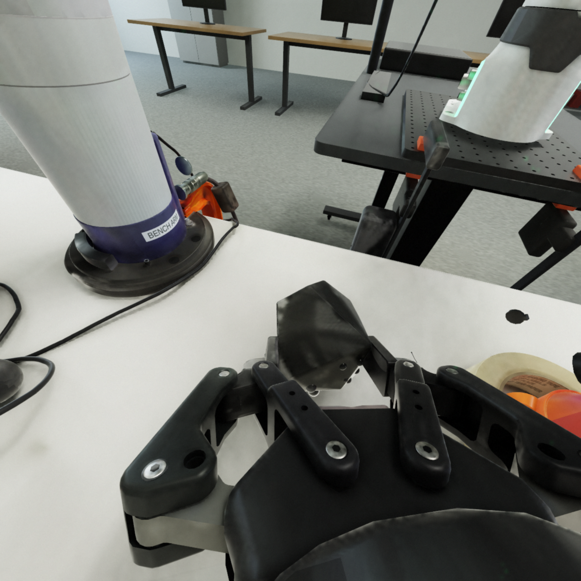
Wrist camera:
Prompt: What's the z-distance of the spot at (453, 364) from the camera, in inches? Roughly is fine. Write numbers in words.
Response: nine inches

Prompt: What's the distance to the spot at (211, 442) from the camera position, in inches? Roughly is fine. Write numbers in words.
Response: four inches

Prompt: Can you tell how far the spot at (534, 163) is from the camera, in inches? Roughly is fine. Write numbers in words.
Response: fifteen inches

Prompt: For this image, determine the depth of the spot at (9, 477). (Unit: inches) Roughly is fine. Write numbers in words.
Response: six inches

